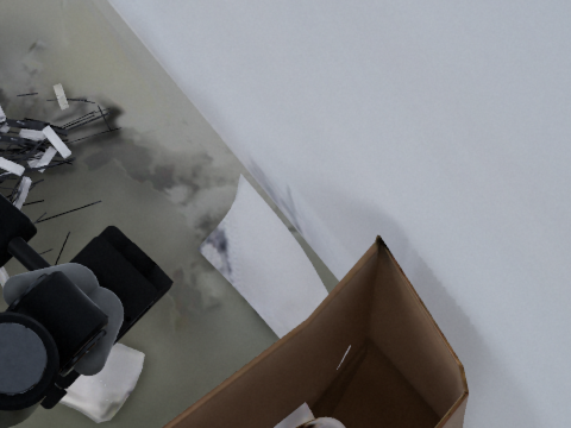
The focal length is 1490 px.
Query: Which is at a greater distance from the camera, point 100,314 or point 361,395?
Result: Point 361,395
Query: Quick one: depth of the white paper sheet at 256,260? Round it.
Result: ~122 centimeters
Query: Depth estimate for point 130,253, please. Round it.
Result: ~114 centimeters
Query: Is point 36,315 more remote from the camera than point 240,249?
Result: No
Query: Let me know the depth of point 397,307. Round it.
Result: ~105 centimeters
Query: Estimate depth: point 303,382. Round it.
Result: ~110 centimeters
